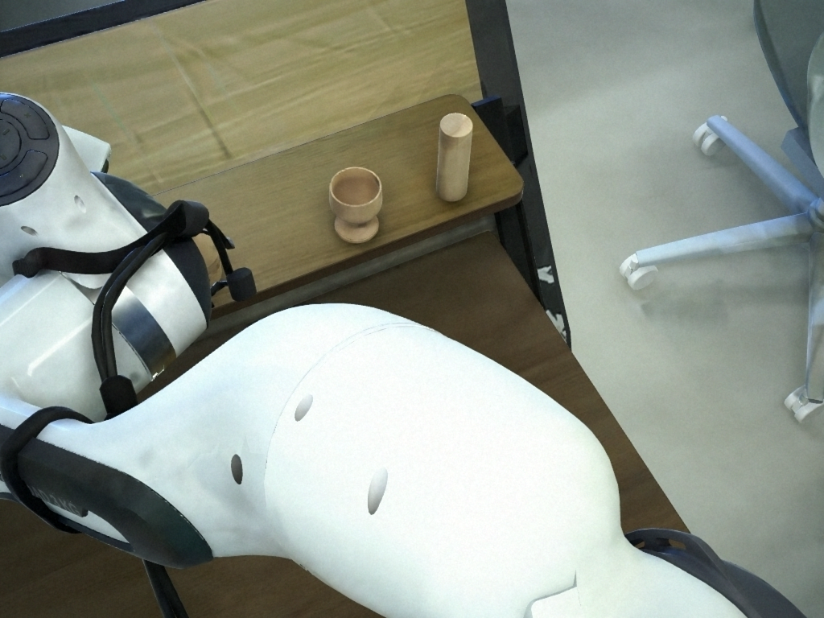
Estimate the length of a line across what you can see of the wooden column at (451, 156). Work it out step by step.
Actual span ≈ 2.9 cm
Edges: (437, 156), (469, 158)
Span in pixels = √((469 - 437)² + (158 - 156)²) = 32 px
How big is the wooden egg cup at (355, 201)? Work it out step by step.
Actual span ≈ 7.0 cm
Edges: (355, 167), (355, 242)
Span in pixels = 242 - 167 = 75 px
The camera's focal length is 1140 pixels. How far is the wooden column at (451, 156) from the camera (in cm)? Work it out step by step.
Depth = focal length · actual span / span in pixels = 1140 · 2.9 / 32 = 103.3 cm
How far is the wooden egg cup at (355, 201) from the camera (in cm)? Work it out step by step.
Depth = focal length · actual span / span in pixels = 1140 · 7.0 / 75 = 106.4 cm
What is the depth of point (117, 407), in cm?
57.7
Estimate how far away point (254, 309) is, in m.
1.151
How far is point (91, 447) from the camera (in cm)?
50.1
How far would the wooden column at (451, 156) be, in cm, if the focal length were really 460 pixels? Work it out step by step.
Depth = focal length · actual span / span in pixels = 460 · 2.9 / 32 = 41.7 cm
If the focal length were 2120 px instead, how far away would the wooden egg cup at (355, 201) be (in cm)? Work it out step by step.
Depth = focal length · actual span / span in pixels = 2120 · 7.0 / 75 = 197.9 cm
